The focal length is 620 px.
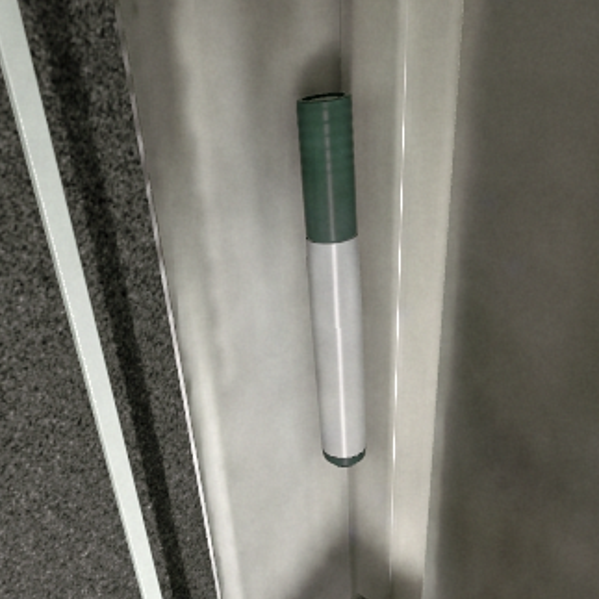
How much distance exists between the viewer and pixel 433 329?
0.229m

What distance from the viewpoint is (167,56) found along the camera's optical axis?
169mm

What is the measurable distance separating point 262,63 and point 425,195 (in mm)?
64

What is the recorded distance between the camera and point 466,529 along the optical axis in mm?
676

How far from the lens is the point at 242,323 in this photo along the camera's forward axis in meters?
0.209

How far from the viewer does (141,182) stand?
2.851 feet

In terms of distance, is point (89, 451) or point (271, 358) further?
point (89, 451)

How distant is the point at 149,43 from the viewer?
6.50 inches

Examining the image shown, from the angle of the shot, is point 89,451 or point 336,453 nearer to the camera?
point 336,453

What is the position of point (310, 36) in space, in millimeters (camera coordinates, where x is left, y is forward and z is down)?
(-2, 196, -77)

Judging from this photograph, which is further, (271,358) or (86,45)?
(86,45)

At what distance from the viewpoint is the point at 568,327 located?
1.675ft

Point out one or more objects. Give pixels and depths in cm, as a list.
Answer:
- green capped marker (338,295): 21.0 cm

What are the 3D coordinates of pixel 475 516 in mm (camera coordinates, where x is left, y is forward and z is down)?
(-189, 658, 237)

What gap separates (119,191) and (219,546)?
0.700 m

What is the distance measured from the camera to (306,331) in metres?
0.229

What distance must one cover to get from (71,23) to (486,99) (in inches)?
20.19

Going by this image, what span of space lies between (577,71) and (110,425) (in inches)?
22.18
